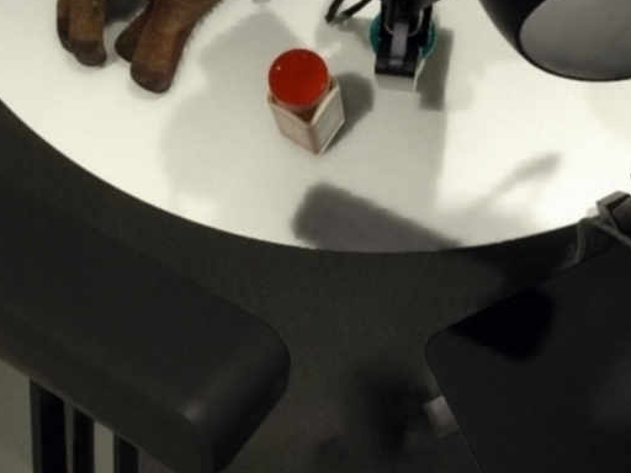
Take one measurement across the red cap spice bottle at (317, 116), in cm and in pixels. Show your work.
True size ≈ 5.5 cm
Edge pixels: (277, 127), (342, 110)
Size in pixels = sqrt((342 - 277)^2 + (127 - 110)^2) = 67 px
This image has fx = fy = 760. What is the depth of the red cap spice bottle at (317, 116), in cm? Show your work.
Depth = focal length * true size / size in pixels = 760 * 5.5 / 67 = 62.4 cm
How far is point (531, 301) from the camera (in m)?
0.53
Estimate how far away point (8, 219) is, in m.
0.20
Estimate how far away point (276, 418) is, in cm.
133.3
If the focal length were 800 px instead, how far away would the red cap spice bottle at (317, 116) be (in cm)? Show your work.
Depth = focal length * true size / size in pixels = 800 * 5.5 / 67 = 65.7 cm
